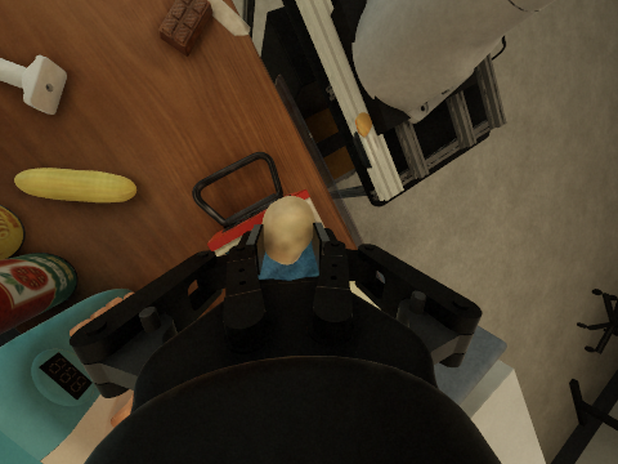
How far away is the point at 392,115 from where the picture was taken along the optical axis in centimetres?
29.1

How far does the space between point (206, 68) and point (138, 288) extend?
280 mm

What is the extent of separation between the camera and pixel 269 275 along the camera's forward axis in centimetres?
24.3

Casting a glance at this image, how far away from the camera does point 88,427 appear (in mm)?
127

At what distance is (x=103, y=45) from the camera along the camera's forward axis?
20.6cm

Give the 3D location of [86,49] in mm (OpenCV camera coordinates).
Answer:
(-235, -192, 201)

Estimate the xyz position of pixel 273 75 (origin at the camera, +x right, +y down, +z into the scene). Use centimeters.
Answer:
(-9.9, -43.0, 54.1)

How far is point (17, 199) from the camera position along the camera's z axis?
0.197m

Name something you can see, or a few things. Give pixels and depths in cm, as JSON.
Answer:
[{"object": "potato", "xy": [281, 239], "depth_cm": 14.6}, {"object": "brown chocolate bar", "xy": [183, 13], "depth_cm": 21.6}, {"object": "yellow corn", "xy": [54, 178], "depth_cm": 18.2}]

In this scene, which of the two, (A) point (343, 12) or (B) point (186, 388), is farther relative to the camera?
(A) point (343, 12)

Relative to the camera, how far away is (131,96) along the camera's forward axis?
8.59 inches

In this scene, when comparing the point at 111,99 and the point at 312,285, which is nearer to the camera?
the point at 312,285

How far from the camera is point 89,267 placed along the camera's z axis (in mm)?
223

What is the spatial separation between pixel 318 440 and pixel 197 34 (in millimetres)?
353

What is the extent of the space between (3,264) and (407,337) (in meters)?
0.312

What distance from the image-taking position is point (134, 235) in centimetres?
23.4

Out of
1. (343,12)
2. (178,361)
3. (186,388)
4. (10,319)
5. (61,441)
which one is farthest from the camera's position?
(343,12)

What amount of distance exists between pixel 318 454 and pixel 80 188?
11.31 inches
